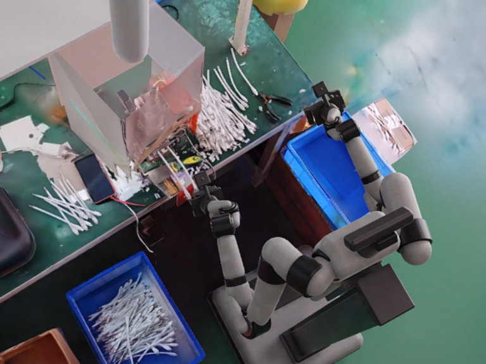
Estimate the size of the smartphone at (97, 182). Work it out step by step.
True span ≈ 15.8 cm
Opposite edges: (84, 157), (106, 198)
Apparent span = √((106 − 84)² + (198 − 157)²) = 47 px
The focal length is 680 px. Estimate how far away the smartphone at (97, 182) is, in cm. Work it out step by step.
Depth = focal length × true span / apparent span = 680 × 15.8 / 47 = 228.6 cm
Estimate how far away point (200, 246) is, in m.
2.96
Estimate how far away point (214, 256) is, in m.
2.95
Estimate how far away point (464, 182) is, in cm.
322.5
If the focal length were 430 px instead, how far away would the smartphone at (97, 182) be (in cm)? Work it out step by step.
Depth = focal length × true span / apparent span = 430 × 15.8 / 47 = 144.6 cm
